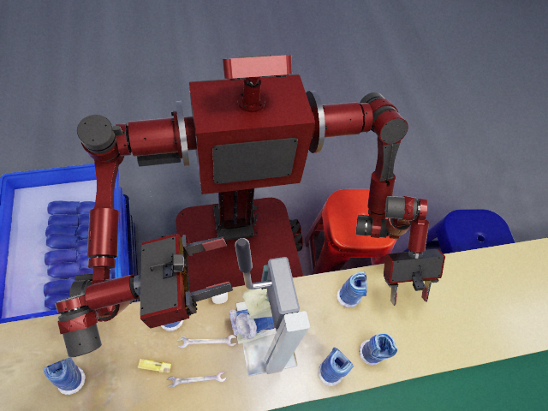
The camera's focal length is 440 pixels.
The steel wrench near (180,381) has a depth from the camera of 125 centimeters.
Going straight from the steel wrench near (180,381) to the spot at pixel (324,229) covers 101 centimeters.
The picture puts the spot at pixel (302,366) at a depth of 130 centimeters.
